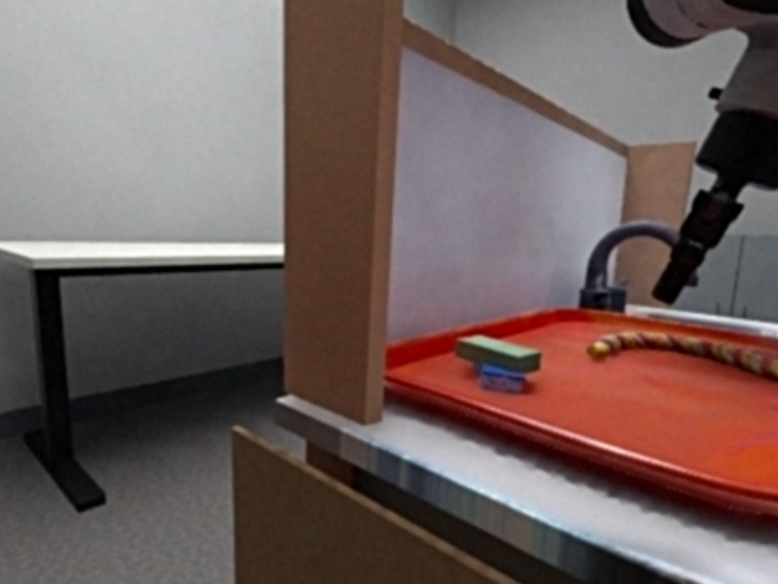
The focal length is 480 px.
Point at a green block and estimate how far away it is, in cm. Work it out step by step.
Position in the image: (515, 363)
Opposite edges: (455, 343), (540, 364)
Size in pixels = sqrt((540 - 455)^2 + (364 - 343)^2) = 88 px
Actual size ≈ 6.6 cm
Distance = focal length * actual size / size in pixels = 480 * 6.6 / 88 = 36.0 cm
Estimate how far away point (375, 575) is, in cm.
23.9
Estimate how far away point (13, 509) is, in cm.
138.9
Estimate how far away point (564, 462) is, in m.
0.25
